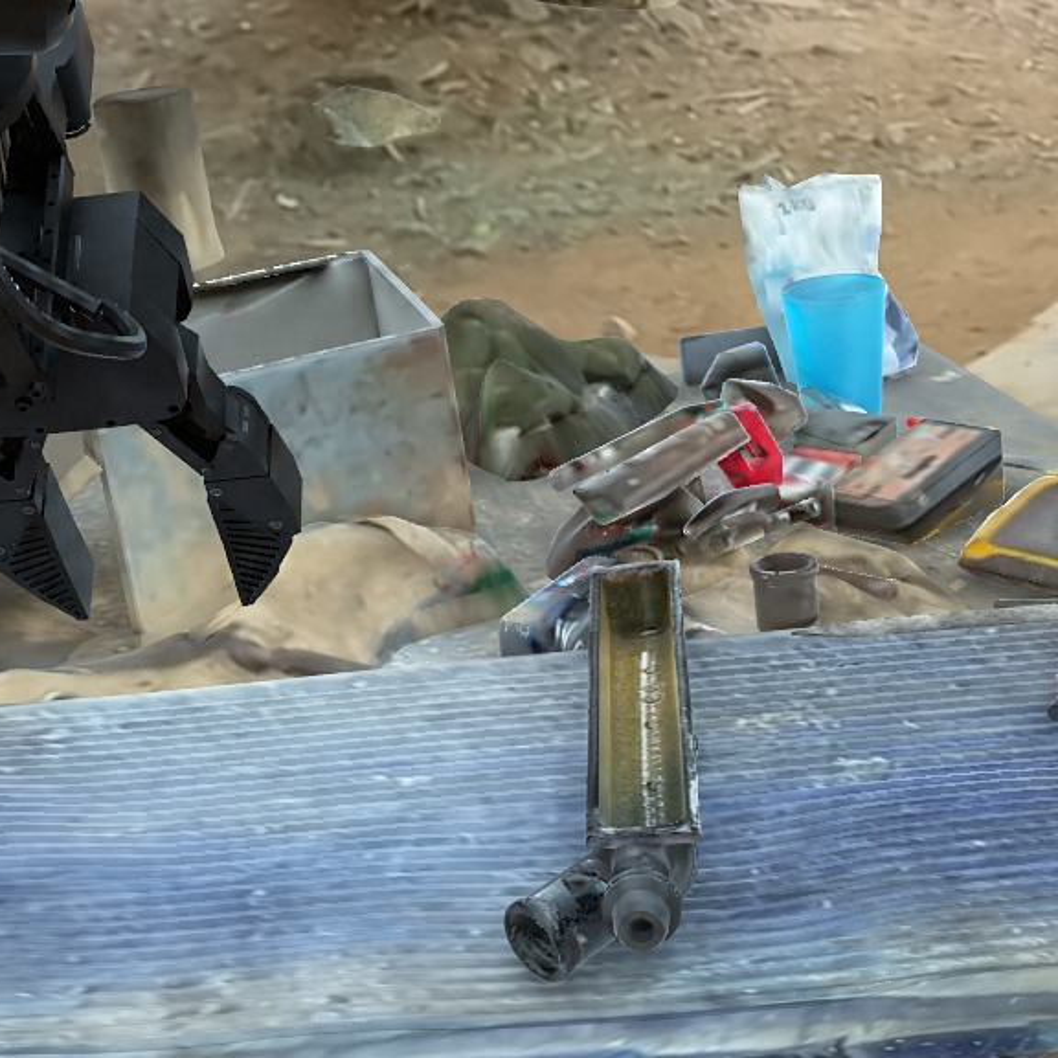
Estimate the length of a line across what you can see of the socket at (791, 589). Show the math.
Real span ≈ 3.3 cm
Opposite edges: (753, 593), (817, 588)
Apparent span = √((817 - 753)² + (593 - 588)²) = 64 px
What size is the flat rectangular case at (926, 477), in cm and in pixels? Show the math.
Real span ≈ 11.0 cm
Opposite edges: (834, 520), (1002, 442)
Apparent span = √((1002 - 834)² + (520 - 442)²) = 185 px
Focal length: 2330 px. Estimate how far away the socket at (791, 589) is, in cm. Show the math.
Depth = focal length · real span / apparent span = 2330 · 3.3 / 64 = 120.1 cm
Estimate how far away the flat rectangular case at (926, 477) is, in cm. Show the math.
Depth = focal length · real span / apparent span = 2330 · 11.0 / 185 = 138.5 cm
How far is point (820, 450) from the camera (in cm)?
142.1
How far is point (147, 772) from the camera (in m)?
1.055
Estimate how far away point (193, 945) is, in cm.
91.7
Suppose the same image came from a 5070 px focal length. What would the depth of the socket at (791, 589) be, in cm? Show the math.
Depth = focal length · real span / apparent span = 5070 · 3.3 / 64 = 261.4 cm
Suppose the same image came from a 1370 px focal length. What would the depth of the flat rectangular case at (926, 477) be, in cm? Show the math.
Depth = focal length · real span / apparent span = 1370 · 11.0 / 185 = 81.5 cm
